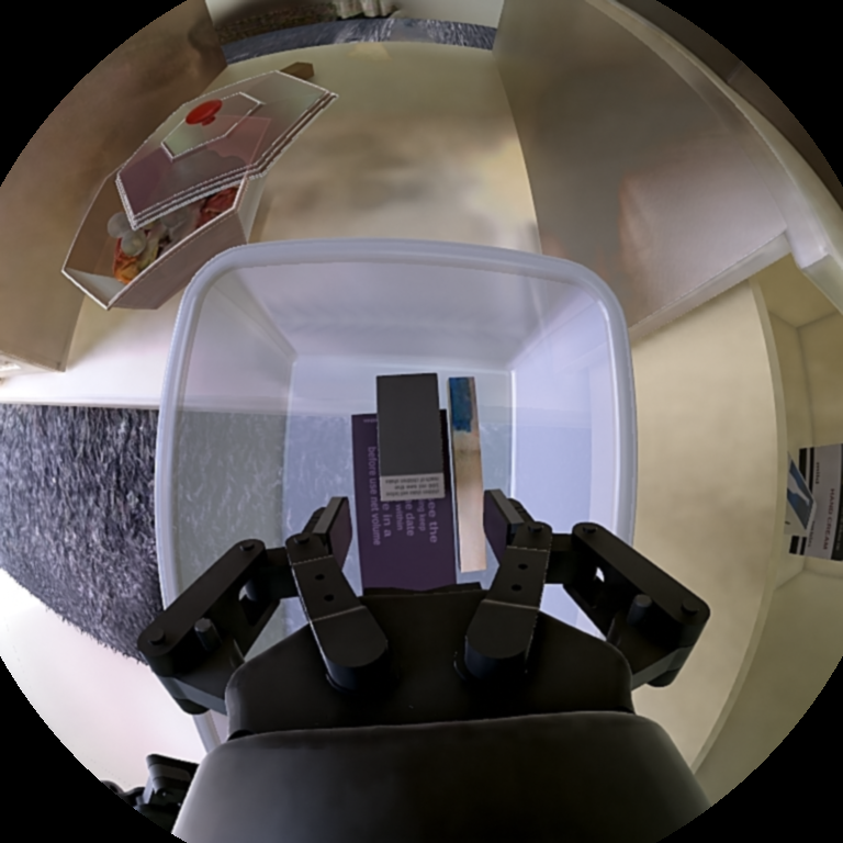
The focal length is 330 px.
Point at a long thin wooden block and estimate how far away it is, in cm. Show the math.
Pixel: (472, 538)
Opposite edges: (461, 376), (473, 570)
Size in the image = sqrt((473 - 461)**2 + (570 - 376)**2) = 194 px
Real size ~ 13.2 cm
Distance from the camera = focal length * real size / size in the image = 330 * 13.2 / 194 = 22.5 cm
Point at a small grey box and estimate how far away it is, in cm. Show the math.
Pixel: (419, 465)
Opposite edges: (405, 374), (412, 499)
Size in the image = sqrt((412 - 405)**2 + (499 - 374)**2) = 125 px
Real size ~ 7.2 cm
Distance from the camera = focal length * real size / size in the image = 330 * 7.2 / 125 = 19.0 cm
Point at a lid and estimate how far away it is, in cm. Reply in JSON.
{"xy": [217, 153], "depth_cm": 17.4}
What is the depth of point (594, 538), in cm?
9.2
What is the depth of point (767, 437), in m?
0.082
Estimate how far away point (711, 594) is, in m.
0.098
